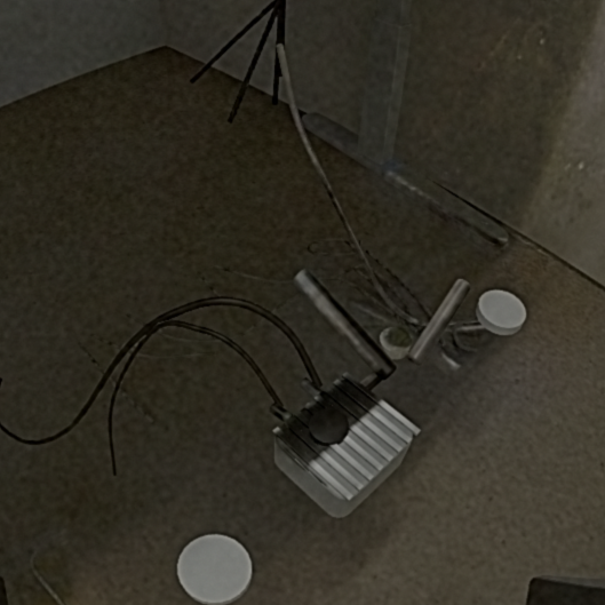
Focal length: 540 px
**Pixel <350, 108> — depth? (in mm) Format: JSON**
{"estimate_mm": 1348}

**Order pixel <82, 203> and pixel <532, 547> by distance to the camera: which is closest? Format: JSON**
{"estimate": "pixel <532, 547>"}

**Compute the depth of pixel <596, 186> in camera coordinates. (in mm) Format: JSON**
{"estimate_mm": 955}

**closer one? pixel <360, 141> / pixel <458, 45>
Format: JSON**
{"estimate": "pixel <458, 45>"}

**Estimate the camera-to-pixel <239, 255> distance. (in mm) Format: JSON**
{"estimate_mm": 1082}

